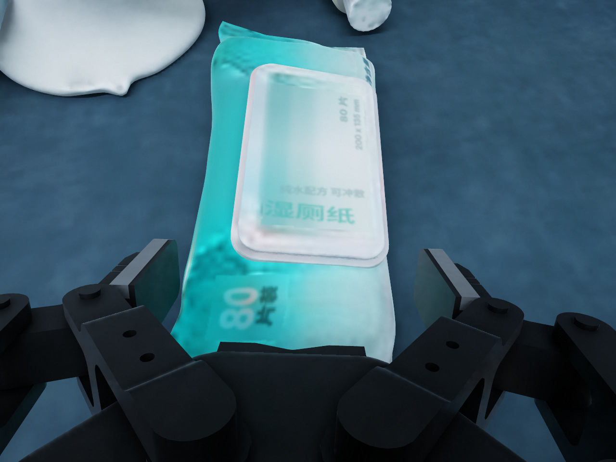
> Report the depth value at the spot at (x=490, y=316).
10.0 cm
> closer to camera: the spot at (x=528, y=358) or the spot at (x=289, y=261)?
the spot at (x=528, y=358)
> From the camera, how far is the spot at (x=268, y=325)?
15.4 cm
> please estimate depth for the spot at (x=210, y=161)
18.4 cm
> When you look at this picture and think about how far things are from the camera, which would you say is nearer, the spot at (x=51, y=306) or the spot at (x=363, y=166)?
the spot at (x=51, y=306)
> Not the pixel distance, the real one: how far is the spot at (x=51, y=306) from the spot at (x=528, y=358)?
11.8 cm
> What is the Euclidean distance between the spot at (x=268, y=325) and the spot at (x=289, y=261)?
2.5 cm
